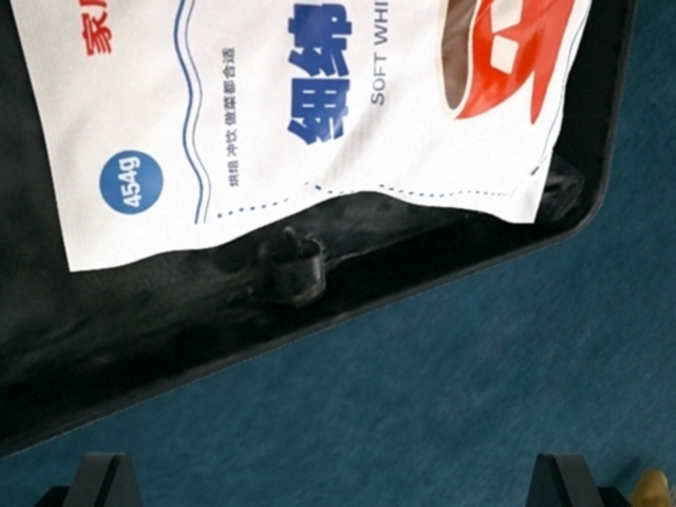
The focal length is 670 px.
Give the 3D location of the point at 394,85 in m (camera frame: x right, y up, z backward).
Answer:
(0.017, 0.052, -0.206)

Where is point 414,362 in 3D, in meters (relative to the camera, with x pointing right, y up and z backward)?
(0.040, -0.056, -0.346)

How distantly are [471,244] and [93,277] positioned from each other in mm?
153

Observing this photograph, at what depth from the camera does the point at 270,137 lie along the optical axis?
213 millimetres

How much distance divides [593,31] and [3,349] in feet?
0.812

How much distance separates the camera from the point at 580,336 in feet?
1.333

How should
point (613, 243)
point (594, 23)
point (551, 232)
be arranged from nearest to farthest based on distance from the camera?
point (594, 23) → point (551, 232) → point (613, 243)

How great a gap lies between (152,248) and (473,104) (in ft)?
0.387

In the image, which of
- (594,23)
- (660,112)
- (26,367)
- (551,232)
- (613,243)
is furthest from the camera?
(613,243)

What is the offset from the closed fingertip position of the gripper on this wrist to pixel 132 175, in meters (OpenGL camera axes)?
(-0.064, 0.066, -0.088)

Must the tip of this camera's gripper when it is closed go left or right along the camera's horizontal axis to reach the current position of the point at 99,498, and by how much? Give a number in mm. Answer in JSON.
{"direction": "left", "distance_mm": 37}

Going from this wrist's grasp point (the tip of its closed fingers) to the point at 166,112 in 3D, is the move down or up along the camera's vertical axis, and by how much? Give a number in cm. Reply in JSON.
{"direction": "up", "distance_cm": 8.4}

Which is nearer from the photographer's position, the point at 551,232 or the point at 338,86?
the point at 338,86

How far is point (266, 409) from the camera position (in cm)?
31.4

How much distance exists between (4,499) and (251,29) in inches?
8.35

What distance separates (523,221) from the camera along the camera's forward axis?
26.4 cm

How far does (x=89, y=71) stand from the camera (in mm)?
191

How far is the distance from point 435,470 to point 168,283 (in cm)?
23.5

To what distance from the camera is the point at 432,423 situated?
38.1 cm

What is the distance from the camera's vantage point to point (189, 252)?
0.807ft

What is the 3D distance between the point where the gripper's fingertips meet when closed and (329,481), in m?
0.254

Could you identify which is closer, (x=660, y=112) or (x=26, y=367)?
(x=26, y=367)

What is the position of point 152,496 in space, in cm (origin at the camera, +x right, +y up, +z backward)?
(-8.5, -11.2, -30.9)

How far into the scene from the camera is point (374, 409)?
351 mm

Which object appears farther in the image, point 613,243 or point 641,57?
point 613,243

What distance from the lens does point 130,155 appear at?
8.17 inches

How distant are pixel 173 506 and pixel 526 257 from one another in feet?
0.698
